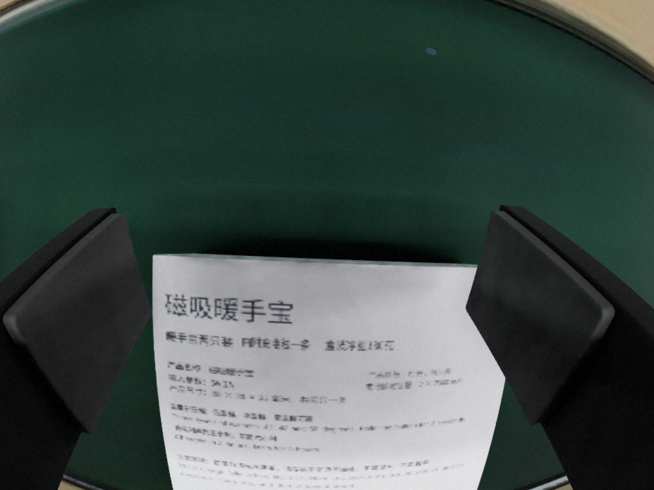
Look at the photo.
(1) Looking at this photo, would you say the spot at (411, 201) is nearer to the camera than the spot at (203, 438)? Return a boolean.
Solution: False
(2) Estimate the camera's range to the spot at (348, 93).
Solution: Approx. 5.5 inches
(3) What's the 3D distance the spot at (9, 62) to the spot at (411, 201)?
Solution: Approx. 11.2 inches
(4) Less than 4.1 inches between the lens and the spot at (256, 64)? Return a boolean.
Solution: False
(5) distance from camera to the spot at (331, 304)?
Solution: Approx. 3.7 inches
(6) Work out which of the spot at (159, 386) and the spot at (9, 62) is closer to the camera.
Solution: The spot at (159, 386)
